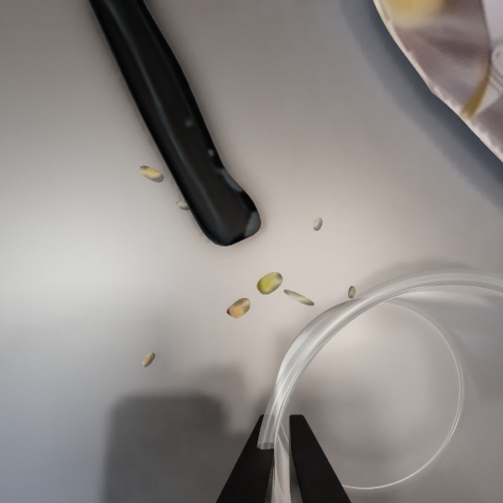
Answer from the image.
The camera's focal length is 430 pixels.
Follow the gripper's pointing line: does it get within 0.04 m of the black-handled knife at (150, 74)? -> no
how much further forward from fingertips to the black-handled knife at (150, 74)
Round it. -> 9 cm
